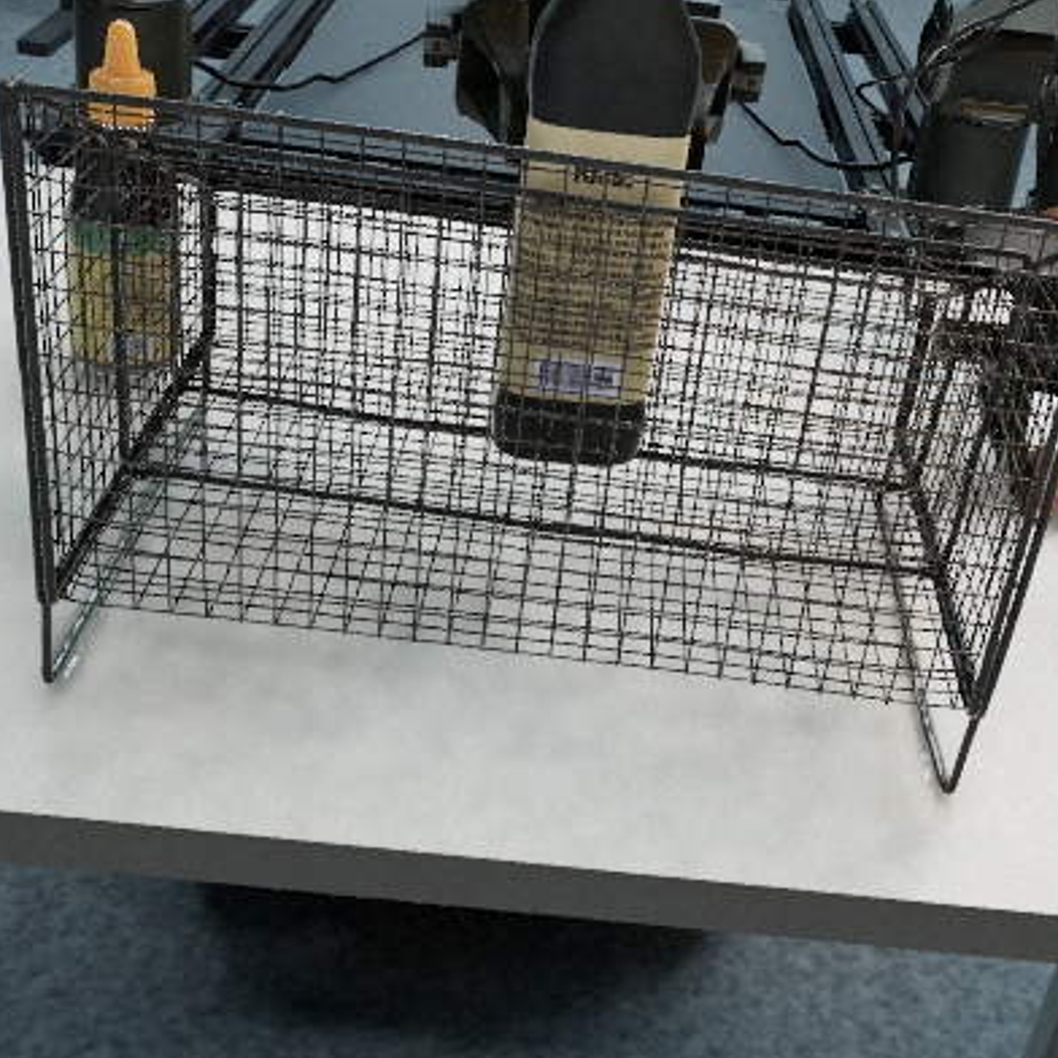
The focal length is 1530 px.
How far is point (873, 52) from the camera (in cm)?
163.4
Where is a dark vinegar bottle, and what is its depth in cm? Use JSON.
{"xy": [616, 66], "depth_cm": 56.0}
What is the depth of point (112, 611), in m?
0.625
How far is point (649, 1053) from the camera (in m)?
1.368
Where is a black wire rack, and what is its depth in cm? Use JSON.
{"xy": [14, 190], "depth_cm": 48.2}
